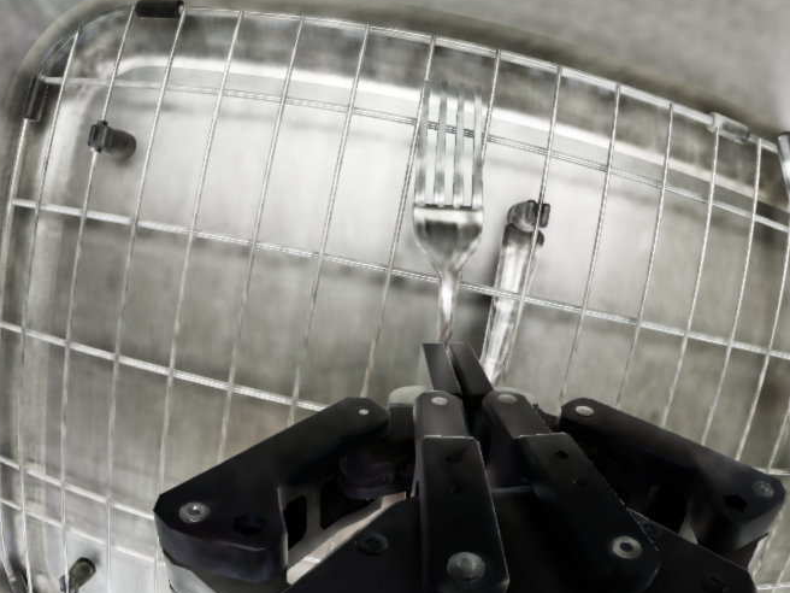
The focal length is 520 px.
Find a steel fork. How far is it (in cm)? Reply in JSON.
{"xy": [446, 233], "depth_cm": 16.7}
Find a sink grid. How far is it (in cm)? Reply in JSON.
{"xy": [84, 570], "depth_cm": 24.0}
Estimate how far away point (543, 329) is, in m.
0.23
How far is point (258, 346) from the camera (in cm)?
23.3
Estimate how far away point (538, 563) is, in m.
0.07
